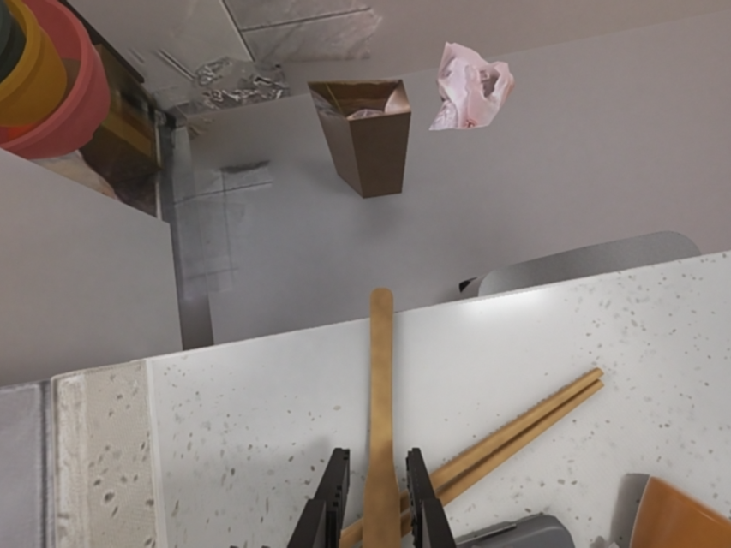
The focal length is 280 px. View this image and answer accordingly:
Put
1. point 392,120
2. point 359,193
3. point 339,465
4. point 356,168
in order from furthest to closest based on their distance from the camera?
point 359,193 > point 356,168 > point 392,120 > point 339,465

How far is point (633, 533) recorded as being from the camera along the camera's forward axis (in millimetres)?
137

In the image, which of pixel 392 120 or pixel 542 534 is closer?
pixel 542 534

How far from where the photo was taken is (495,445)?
0.15 metres

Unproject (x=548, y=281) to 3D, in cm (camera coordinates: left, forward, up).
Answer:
(-46.3, 68.2, -1.7)

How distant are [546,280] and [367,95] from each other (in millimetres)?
628

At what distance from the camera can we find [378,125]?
0.69m

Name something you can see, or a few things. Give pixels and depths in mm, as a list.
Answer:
- wooden chopstick [477, 454]: 151 mm
- wooden spatula [374, 521]: 146 mm
- brown container [369, 145]: 767 mm

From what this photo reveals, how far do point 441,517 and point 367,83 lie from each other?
79.6cm

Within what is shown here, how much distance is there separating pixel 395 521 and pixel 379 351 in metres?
0.08

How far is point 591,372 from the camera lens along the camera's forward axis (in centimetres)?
15.5

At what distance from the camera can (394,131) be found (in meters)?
0.72

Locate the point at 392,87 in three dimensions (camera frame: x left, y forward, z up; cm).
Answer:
(-6.7, 67.3, 44.5)

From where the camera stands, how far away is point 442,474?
0.494 feet

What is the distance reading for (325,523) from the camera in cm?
9.6

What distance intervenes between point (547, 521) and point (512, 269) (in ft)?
2.08

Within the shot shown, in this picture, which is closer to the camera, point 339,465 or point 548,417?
point 339,465

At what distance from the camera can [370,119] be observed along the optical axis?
0.67 m
